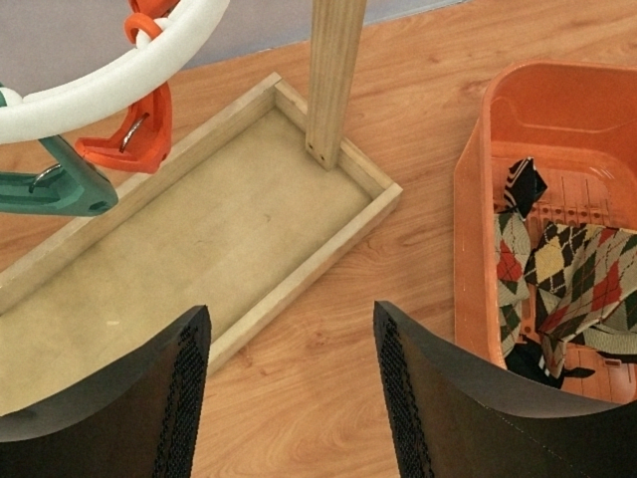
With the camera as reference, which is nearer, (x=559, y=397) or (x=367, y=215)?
(x=559, y=397)

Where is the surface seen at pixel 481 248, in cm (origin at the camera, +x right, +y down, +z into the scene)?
(16.3, 0.9, 48.3)

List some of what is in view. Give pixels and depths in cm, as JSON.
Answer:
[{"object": "white hanger", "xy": [103, 89], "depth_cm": 11.9}, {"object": "black sock", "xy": [522, 200], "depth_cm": 58.3}, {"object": "argyle sock", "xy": [585, 303], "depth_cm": 53.5}]

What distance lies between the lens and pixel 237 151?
0.657m

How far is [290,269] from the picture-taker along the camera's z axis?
60.1 centimetres

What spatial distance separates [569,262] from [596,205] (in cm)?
11.6

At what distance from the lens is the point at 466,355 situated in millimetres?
95

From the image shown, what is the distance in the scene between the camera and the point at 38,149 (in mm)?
657

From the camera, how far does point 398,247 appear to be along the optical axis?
24.50 inches

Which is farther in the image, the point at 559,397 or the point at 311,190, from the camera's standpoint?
the point at 311,190

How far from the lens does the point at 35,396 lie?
1.774 ft

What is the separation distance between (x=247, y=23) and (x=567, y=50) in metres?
0.488

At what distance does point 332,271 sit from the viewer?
0.609m

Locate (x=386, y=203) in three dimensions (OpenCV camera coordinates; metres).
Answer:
(0.082, -0.043, 0.583)

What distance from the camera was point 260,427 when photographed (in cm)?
54.2

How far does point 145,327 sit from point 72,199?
43.3 cm

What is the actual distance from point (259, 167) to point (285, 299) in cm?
19.6

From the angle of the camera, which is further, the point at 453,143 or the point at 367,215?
the point at 453,143
